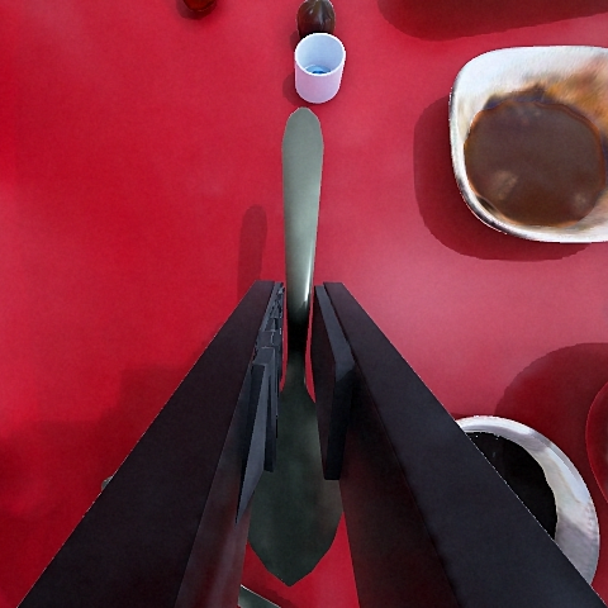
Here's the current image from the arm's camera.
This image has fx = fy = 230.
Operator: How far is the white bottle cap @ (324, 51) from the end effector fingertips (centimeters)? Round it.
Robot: 18
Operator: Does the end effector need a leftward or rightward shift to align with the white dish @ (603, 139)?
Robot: right
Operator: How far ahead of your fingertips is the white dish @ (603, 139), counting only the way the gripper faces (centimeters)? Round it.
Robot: 9
